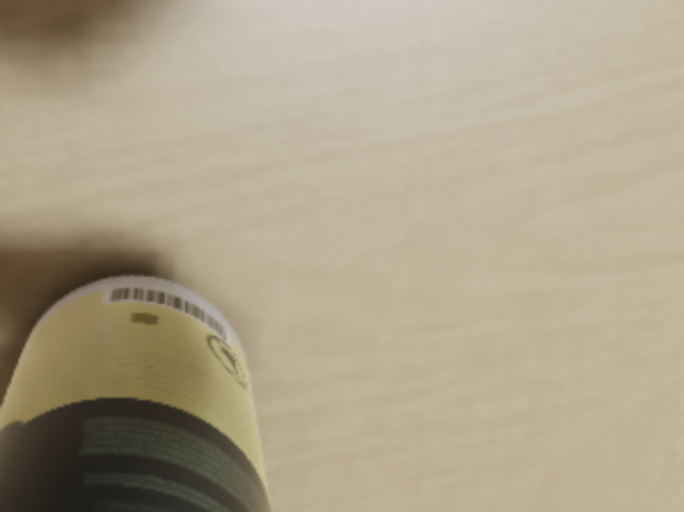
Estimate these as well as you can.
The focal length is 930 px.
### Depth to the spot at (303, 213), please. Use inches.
13.0

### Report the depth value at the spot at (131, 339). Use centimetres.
26.6

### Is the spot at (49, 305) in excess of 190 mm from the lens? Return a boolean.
true

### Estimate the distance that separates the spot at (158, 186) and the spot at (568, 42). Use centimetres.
14.5

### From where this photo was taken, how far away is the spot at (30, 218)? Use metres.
0.313

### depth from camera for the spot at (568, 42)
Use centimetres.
32.9

